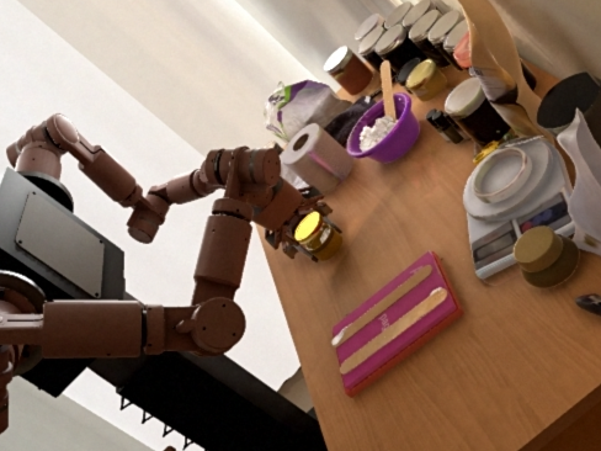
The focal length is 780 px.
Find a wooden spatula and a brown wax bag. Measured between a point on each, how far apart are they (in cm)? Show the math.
Wooden spatula: pixel (400, 325), depth ≈ 115.1 cm
Brown wax bag: pixel (496, 64), depth ≈ 112.4 cm
Difference across the image ≈ 40.0 cm
Depth difference = 115.1 - 112.4 = 2.7 cm
Straight-line distance = √(difference across the image² + depth difference²) = √(40.0² + 2.7²) = 40.1 cm
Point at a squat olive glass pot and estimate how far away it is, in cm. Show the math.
Pixel: (569, 253)
Opposite edges: (530, 284), (576, 244)
Size in the image = √((576 - 530)² + (284 - 244)²) = 61 px
Physical size ≈ 7.5 cm
Distance from the camera = focal length · physical size / size in the image = 780 · 7.5 / 61 = 95.9 cm
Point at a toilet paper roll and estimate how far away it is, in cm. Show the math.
Pixel: (325, 158)
Opposite edges: (293, 137), (342, 181)
Size in the image = √((342 - 293)² + (181 - 137)²) = 66 px
Physical size ≈ 14.6 cm
Distance from the camera = focal length · physical size / size in the image = 780 · 14.6 / 66 = 172.5 cm
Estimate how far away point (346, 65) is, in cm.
178.9
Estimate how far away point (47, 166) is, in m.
1.606
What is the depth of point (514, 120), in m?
1.178
